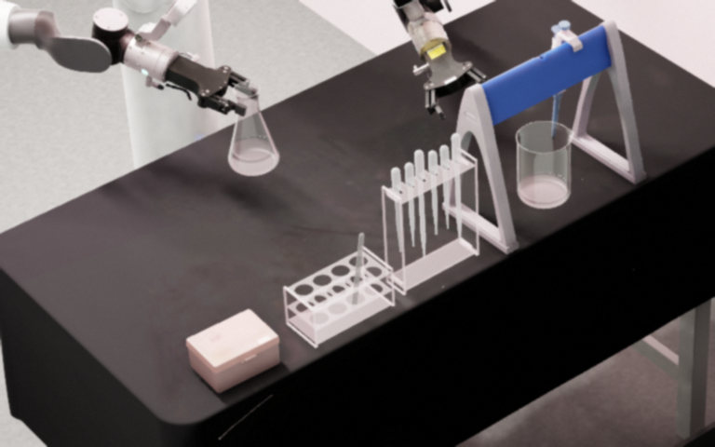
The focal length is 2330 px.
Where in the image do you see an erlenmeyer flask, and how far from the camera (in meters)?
(250, 137), 3.810 meters

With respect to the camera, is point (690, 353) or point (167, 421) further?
point (690, 353)

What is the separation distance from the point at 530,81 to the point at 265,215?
1.649ft

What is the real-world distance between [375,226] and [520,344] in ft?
1.03

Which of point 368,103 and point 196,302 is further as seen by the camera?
point 368,103

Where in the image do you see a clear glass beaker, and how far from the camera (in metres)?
(537, 169), 3.762 metres

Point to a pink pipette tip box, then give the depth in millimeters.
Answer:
(218,357), 3487 millimeters

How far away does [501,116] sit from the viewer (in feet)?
12.01

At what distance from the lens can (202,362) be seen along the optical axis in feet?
11.50

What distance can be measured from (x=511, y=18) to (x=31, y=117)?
154.1cm

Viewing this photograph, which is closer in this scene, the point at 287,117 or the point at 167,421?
the point at 167,421

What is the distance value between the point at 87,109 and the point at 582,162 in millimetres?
1818

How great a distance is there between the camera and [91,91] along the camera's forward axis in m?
5.47

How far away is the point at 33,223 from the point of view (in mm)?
3862

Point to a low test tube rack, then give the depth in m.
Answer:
[307, 320], 3.557 m

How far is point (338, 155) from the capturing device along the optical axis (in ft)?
13.01

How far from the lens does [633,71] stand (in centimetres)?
411.7

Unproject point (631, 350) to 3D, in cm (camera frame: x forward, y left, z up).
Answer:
(464.7, -54.8, -25.4)

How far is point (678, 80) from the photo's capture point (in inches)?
160.92

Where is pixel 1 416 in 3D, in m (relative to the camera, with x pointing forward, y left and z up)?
(4.594, 0.703, -0.381)

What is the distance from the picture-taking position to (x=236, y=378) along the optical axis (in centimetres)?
351.0

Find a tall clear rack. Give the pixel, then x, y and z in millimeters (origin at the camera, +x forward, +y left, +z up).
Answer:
[465,167], at (3616, -169, 88)
